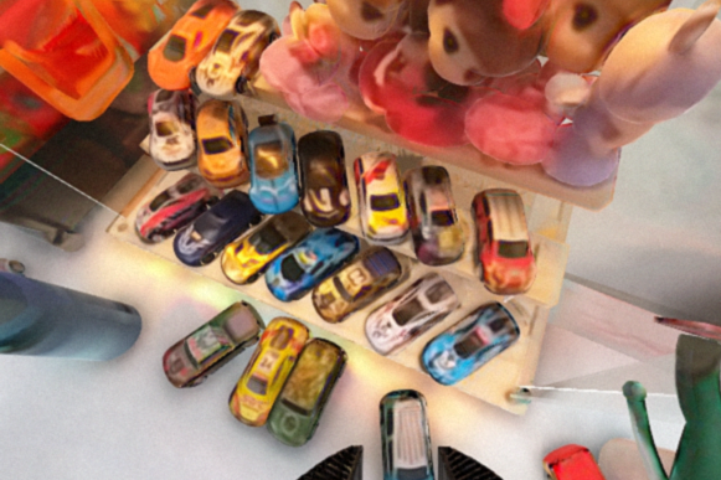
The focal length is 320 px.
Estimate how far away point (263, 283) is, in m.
0.227
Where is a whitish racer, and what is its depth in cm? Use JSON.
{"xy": [403, 326], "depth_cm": 19.7}
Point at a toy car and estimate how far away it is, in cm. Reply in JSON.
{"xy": [436, 222], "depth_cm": 18.4}
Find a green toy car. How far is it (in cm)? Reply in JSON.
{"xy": [292, 416], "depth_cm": 19.3}
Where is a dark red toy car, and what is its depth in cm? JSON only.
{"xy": [202, 360], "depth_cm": 20.1}
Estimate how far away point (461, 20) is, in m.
0.125
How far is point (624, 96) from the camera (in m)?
0.114
